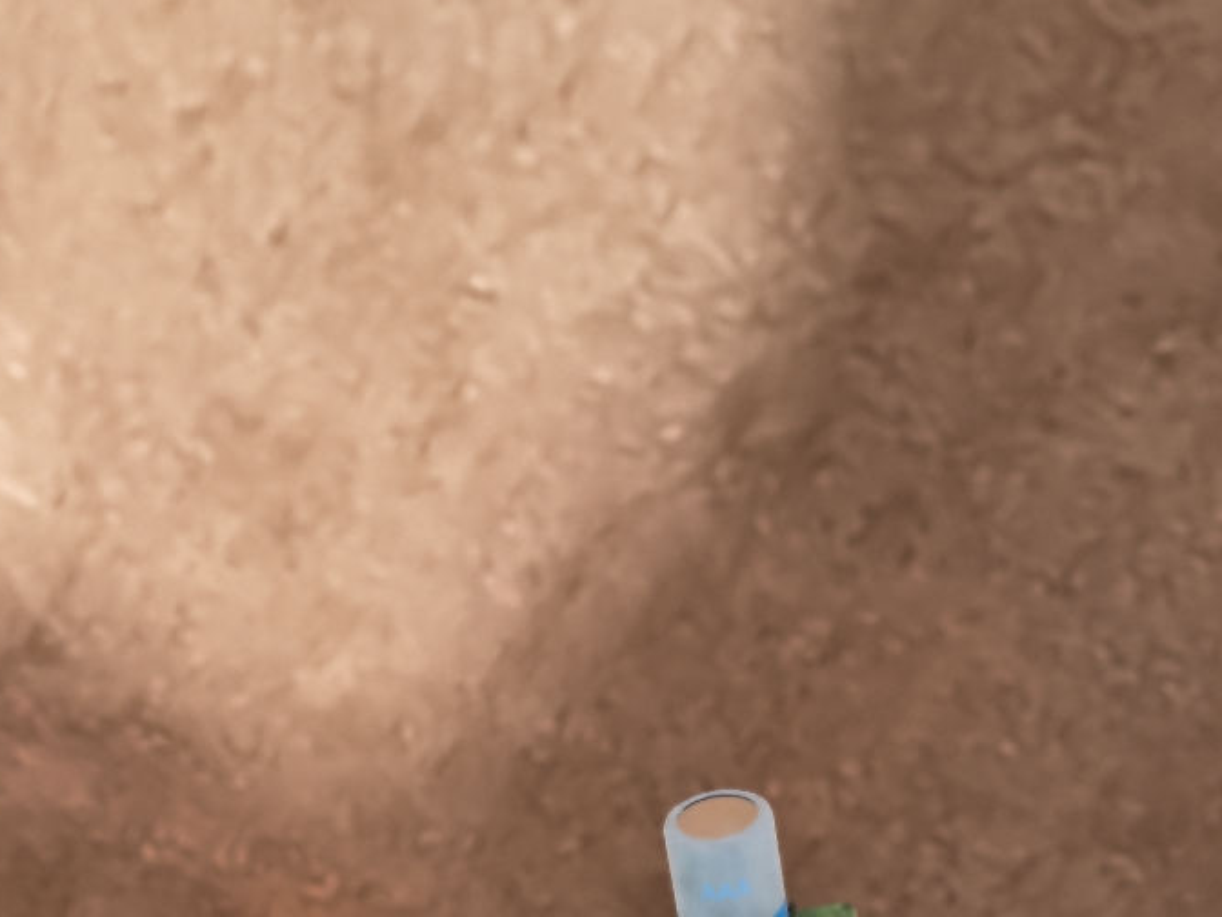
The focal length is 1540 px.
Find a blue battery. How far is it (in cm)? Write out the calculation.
Location: (711, 865)
Endpoints: (669, 865), (777, 849)
Size in the image = √((777 - 669)² + (865 - 849)²) = 109 px
Actual size ≈ 1.0 cm
Depth = focal length × actual size / size in the image = 1540 × 1.0 / 109 = 14.1 cm
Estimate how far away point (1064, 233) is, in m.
0.187
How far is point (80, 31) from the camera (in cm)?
17.6
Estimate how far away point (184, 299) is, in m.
0.185
